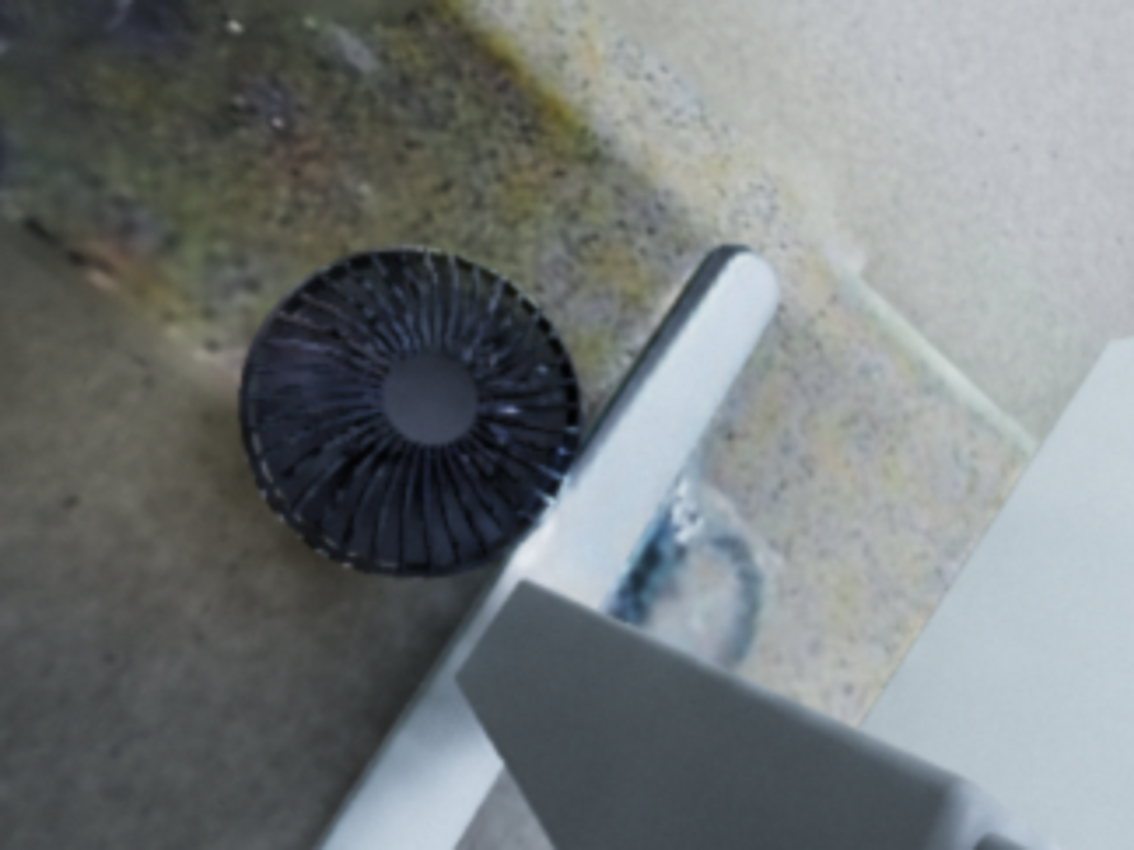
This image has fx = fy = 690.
Input: How wide is the black round disc near x=442, y=411, so I know how far to open the claw?
Output: about 20.2 cm
Input: What's the depth to the black round disc near x=442, y=411?
Output: about 40.9 cm
